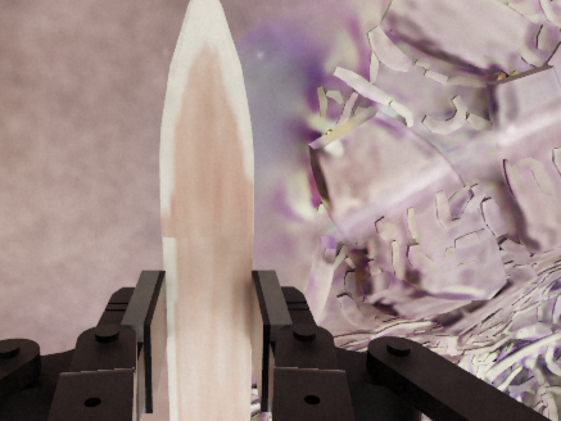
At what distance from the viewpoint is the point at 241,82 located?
135 mm

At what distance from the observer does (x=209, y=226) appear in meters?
0.146

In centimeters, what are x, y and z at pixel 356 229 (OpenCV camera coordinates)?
(3.1, 0.8, 23.2)

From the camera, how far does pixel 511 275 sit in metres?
0.283

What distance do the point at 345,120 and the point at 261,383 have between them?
0.126 meters

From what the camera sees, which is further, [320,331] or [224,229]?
[224,229]

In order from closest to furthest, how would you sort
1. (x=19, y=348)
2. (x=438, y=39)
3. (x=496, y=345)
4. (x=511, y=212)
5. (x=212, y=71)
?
(x=19, y=348) → (x=212, y=71) → (x=438, y=39) → (x=511, y=212) → (x=496, y=345)

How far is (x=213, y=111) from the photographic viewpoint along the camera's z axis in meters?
0.136

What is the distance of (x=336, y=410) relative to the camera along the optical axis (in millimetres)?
83

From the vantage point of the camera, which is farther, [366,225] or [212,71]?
[366,225]

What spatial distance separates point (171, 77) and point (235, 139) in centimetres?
2.2

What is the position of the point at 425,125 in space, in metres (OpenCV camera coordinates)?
(0.060, -0.036, 0.232)

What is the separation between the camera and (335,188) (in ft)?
0.726

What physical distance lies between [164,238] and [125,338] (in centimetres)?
4.1

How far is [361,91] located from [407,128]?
0.078 feet

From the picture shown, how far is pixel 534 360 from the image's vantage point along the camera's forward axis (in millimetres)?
382

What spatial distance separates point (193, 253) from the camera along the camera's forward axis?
14.8 centimetres
